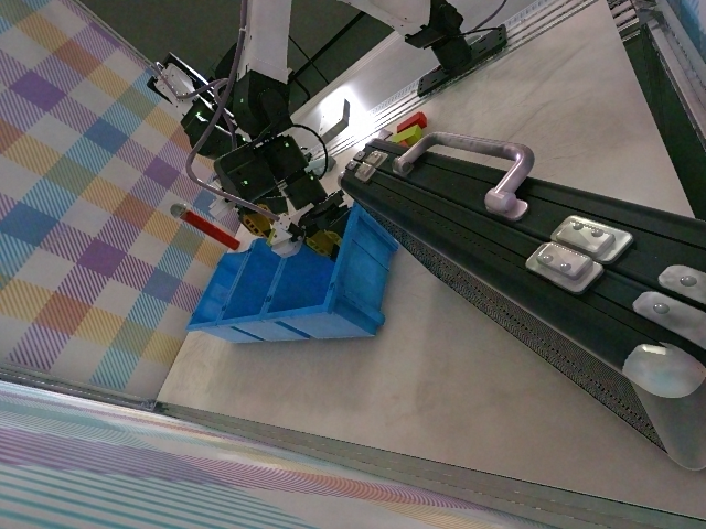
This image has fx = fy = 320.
The red toy microphone at (193,218): how much farther than the surface at (496,284) (cm)? No need to be exact. Just the number.
83
Work out how far the black case at (553,272) is from the camera's viewpoint. (Unit: cm) No need to be exact. Just the number.
14
Can you tell how far the blue bin at (216,302) is from the camera (cm)? No need to be exact. Just the number.
75
How far off is the surface at (308,192) from whoever took this picture (cm)? No need to be exact. Just the number.
49
Depth of the surface at (335,330) from the viewer (cm)? No need to be exact. Just the number.
49
